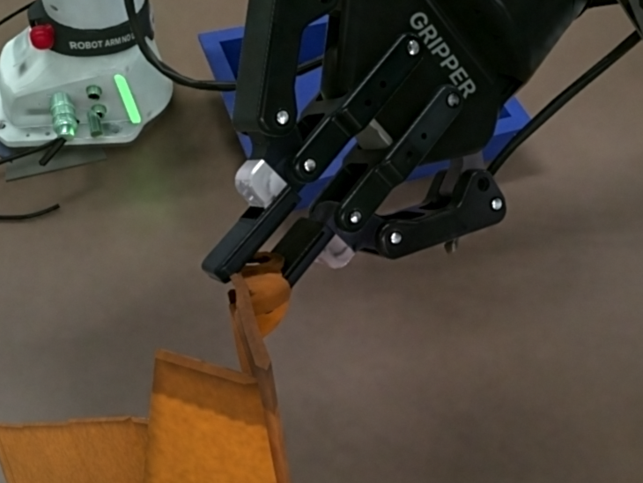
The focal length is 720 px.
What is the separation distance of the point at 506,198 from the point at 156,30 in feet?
1.802

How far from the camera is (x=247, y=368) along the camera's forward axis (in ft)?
0.736

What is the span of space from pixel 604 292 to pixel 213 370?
2.355 ft

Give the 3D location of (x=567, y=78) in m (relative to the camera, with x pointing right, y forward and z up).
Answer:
(0.358, 1.030, 0.237)

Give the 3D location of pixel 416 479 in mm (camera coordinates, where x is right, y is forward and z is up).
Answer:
(90, 687, -225)

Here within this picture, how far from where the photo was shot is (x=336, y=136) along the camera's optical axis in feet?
0.807

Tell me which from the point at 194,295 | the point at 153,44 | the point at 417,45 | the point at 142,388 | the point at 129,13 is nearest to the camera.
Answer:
the point at 417,45

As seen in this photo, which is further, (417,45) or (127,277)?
(127,277)

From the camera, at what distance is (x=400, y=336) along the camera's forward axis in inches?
30.49

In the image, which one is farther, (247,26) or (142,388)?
(142,388)

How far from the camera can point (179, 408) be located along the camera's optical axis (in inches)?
8.14

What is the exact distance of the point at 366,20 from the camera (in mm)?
251

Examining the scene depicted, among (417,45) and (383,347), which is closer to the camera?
(417,45)

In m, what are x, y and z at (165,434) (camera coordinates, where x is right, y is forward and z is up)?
(-0.045, 0.214, -0.056)

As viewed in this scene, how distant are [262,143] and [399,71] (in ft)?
0.176

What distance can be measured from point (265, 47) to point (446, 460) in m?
0.557

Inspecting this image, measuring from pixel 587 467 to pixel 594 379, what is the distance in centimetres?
9.7

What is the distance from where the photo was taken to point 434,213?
271mm

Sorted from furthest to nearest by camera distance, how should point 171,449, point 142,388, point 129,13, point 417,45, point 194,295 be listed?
point 194,295 > point 142,388 > point 129,13 > point 417,45 > point 171,449

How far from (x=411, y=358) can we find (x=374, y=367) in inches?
1.61

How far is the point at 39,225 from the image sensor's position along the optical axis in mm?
834

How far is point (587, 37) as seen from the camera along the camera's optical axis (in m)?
1.088

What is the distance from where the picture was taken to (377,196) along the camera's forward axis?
0.843 ft
